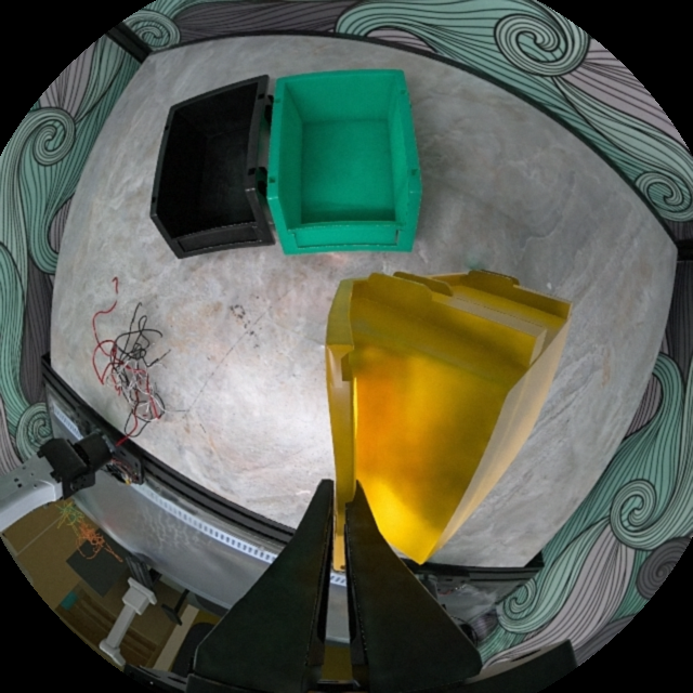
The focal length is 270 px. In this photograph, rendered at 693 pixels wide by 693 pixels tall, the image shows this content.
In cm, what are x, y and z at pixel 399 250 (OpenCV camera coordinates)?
(4.8, -8.8, 23.5)

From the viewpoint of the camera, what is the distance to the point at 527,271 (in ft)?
0.83

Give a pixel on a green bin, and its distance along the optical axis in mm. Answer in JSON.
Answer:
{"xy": [357, 166], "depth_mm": 245}

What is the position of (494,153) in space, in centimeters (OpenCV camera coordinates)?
(17.3, -22.6, 22.9)

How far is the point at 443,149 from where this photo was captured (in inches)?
9.28

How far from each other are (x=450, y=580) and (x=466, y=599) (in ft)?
0.52

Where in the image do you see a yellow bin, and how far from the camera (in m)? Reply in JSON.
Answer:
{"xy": [433, 412], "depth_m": 0.071}

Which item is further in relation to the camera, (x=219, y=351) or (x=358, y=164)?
(x=219, y=351)

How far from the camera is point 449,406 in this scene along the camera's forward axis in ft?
0.22

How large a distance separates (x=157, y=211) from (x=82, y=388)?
0.41m

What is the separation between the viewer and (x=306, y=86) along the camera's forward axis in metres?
0.17

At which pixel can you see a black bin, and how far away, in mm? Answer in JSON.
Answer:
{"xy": [225, 195], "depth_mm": 260}

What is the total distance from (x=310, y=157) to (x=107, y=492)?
758 millimetres

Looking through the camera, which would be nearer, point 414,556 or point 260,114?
point 414,556

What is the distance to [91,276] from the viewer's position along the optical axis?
0.30 meters

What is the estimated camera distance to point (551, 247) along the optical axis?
244 millimetres

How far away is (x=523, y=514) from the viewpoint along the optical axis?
0.32m

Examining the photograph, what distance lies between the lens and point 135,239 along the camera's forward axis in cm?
28.1
